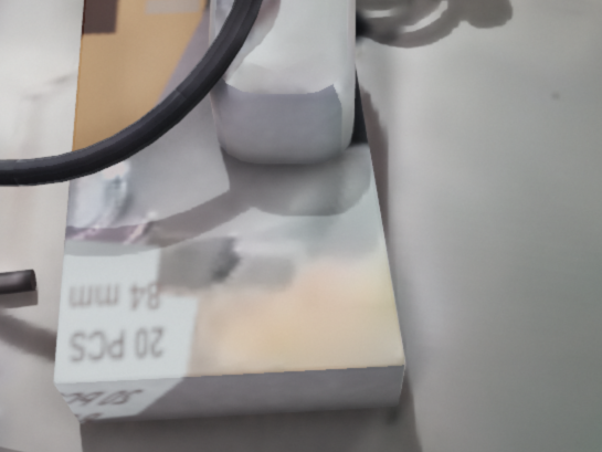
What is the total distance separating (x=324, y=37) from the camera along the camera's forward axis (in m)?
0.178

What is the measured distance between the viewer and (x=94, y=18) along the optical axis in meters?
0.212

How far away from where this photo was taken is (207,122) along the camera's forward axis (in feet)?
0.639

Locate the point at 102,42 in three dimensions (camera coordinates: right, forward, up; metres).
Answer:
(-0.045, 0.208, 0.042)

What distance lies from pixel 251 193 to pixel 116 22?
5.9 cm

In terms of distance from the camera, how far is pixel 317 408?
0.590 feet

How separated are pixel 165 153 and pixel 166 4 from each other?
44 millimetres

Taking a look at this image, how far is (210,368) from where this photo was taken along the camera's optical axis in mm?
165

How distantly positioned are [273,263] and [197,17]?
69 mm

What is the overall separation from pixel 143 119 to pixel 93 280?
1.26 inches

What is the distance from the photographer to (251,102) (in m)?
0.174

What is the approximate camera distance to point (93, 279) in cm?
17.5

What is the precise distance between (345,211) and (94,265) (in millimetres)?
50

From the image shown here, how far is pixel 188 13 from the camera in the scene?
0.212 m

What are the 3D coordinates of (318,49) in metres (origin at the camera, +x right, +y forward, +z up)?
(0.003, 0.176, 0.035)

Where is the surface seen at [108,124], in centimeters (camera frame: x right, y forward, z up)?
(-4.1, 19.5, 2.2)

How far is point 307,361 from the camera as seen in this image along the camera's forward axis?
0.165m
